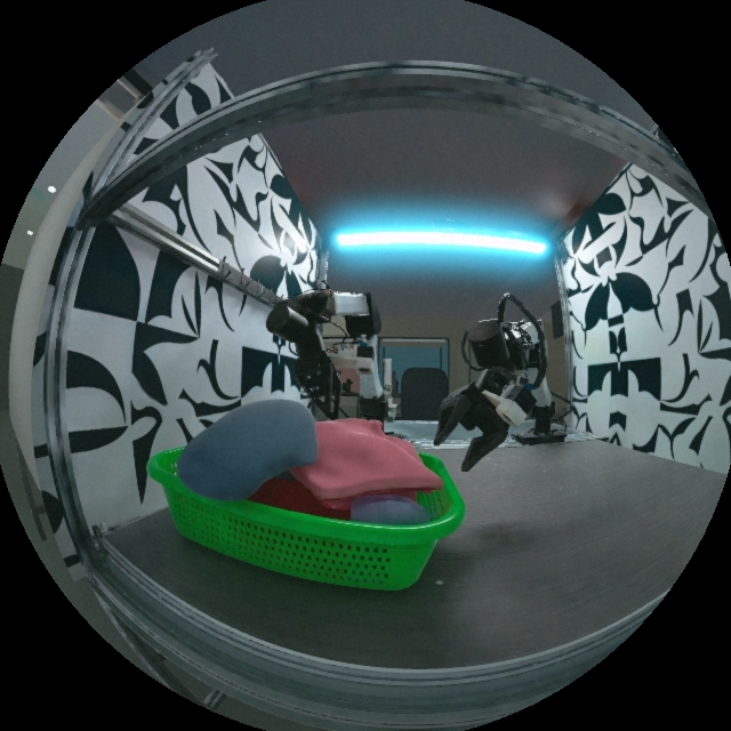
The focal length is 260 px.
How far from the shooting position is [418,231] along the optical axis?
1.101 metres

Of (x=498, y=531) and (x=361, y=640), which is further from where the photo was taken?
(x=498, y=531)

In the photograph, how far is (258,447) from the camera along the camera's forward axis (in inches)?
7.41

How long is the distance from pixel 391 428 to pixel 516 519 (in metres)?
0.837

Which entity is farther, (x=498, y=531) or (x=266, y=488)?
(x=498, y=531)

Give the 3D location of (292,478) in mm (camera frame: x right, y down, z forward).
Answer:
(-79, 123, 259)

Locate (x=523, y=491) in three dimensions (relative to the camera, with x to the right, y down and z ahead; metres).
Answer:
(0.304, 0.243, 0.397)

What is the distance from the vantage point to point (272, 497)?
227 mm

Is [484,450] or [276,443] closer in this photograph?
[276,443]

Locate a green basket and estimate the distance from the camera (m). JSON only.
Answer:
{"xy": [403, 564], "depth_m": 0.178}

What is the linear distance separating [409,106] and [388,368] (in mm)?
1484

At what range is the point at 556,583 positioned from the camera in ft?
0.490

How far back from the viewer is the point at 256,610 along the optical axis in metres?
0.145

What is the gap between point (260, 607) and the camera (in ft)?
0.493

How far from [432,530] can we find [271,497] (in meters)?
0.158

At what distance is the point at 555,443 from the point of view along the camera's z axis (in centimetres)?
71.3

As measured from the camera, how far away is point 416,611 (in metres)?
0.158

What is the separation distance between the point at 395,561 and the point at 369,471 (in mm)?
88
